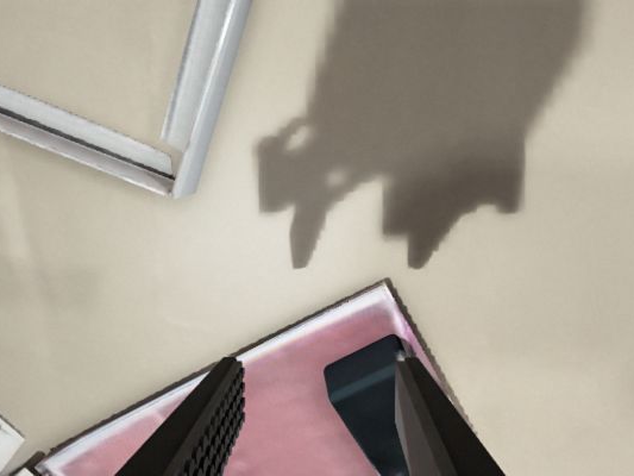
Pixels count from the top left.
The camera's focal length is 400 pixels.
Query: camera to the spot at (x=190, y=226) distance pls
In cm, please. A rough figure will do. Digits only.
Result: 20
Query: The spot at (x=518, y=244): less than 10 centimetres from camera?
Result: Nope
Query: please estimate depth for the spot at (x=29, y=106)
In cm, please. A rough figure will do. Digits only.
Result: 18
Query: What is the distance between the camera and the spot at (x=383, y=442)? In cm, please. A rough figure will do. Digits only.
Result: 20
Query: Estimate the distance that separates the spot at (x=572, y=273) and the spot at (x=383, y=442). In cm, please. A rough figure will do. Digits only.
Result: 13
Query: Estimate the camera's range to the spot at (x=39, y=64). In cm, please. A rough figure will do. Digits only.
Result: 18
Query: Depth estimate for the spot at (x=572, y=273), please. In cm, please. A rough figure will do. Digits only.
Result: 20
